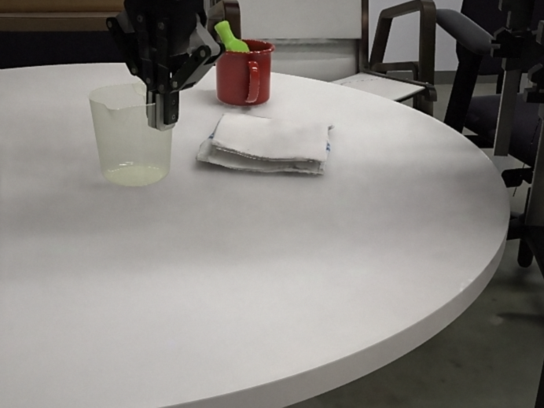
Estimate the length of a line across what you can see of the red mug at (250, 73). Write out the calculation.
Actual size ≈ 7.9 cm
Edges: (215, 70), (270, 75)
Size in pixels = sqrt((270 - 215)^2 + (75 - 70)^2) = 55 px
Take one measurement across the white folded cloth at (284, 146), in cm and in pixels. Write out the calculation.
Actual size ≈ 15.0 cm
Edges: (208, 138), (329, 151)
Size in pixels = sqrt((329 - 208)^2 + (151 - 138)^2) = 122 px
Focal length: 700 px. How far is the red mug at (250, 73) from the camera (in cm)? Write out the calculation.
Depth = focal length * actual size / size in pixels = 700 * 7.9 / 55 = 100.5 cm
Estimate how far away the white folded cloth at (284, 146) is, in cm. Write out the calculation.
Depth = focal length * actual size / size in pixels = 700 * 15.0 / 122 = 86.1 cm
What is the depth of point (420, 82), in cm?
172.7
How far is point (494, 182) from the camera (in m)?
0.784
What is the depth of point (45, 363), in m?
0.460
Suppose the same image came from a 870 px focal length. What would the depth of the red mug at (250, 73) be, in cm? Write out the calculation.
Depth = focal length * actual size / size in pixels = 870 * 7.9 / 55 = 125.0 cm
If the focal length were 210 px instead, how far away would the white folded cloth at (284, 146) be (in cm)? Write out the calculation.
Depth = focal length * actual size / size in pixels = 210 * 15.0 / 122 = 25.8 cm
